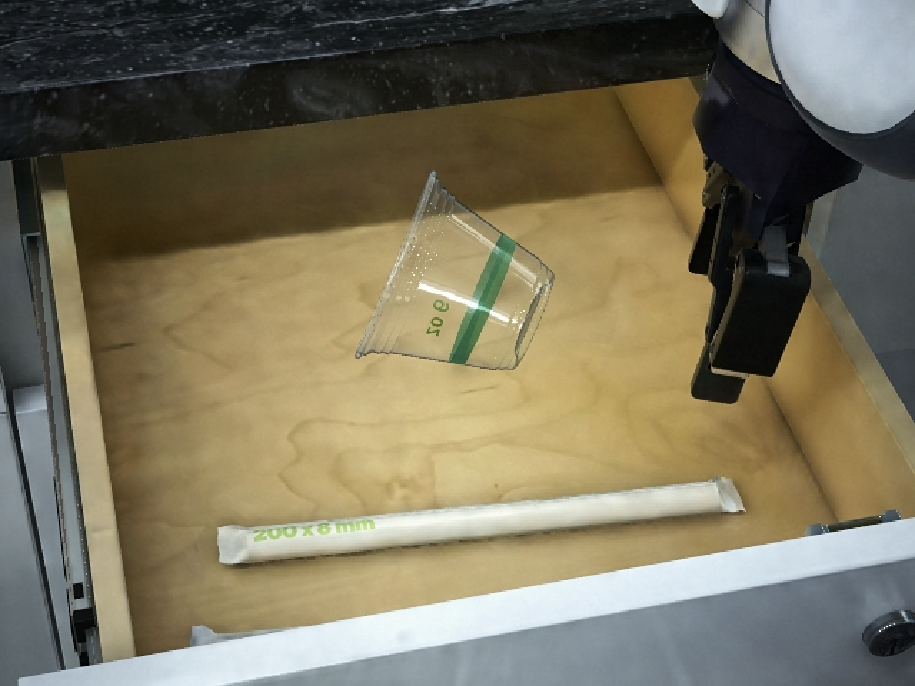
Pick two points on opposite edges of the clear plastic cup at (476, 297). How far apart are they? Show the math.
Actual size: about 7.7 cm
Edges: (394, 263), (538, 323)
Size in the image = sqrt((538 - 394)^2 + (323 - 263)^2) = 156 px
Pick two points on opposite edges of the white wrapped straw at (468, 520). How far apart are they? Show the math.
Actual size: about 23.8 cm
Edges: (219, 546), (737, 494)
Size in the image = sqrt((737 - 219)^2 + (546 - 494)^2) = 521 px
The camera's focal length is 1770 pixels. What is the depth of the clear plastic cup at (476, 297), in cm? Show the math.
Distance = focal length * actual size / size in the image = 1770 * 7.7 / 156 = 87.4 cm
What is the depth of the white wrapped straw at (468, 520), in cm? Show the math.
Distance = focal length * actual size / size in the image = 1770 * 23.8 / 521 = 80.9 cm
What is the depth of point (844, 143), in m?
0.543
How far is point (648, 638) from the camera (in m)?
0.667
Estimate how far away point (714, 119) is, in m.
0.717
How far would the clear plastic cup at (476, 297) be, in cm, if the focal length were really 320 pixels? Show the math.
Distance = focal length * actual size / size in the image = 320 * 7.7 / 156 = 15.8 cm
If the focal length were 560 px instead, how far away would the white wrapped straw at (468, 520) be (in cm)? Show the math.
Distance = focal length * actual size / size in the image = 560 * 23.8 / 521 = 25.6 cm
